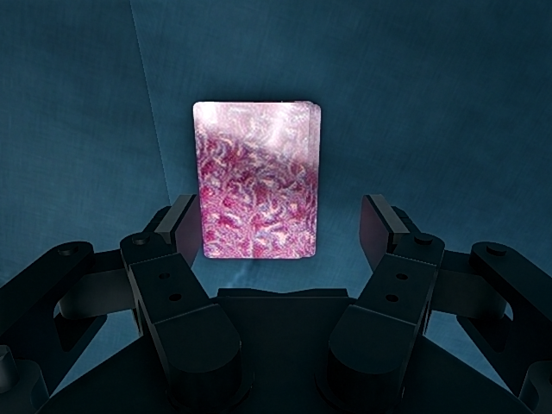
fingertip approach distance the pink patterned rectangle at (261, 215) = 1.8in
hand lateral shift for the pink card at (310, 155) = Right: 0.6in
sideways move to the pink patterned rectangle = Left: 0.4in
side shift to align with point (490, 223) = Right: 4.7in
move to point (108, 4) in tool frame = Left: 3.1in / up: 3.2in / forward: 2.0in
jaw tips to point (254, 274) forward along the gripper's axis = 2.0in
end effector approach offset of the pink card at (310, 155) = 1.9in
gripper advance to level with point (490, 223) = 2.1in
